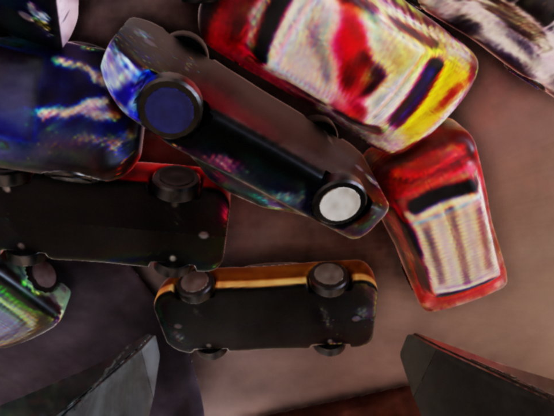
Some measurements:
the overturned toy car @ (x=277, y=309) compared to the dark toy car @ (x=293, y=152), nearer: the dark toy car
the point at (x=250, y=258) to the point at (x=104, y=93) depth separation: 0.056 metres
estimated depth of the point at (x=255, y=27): 0.079 metres
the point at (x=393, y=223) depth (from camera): 0.115 metres
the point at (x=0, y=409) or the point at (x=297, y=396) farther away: the point at (x=297, y=396)
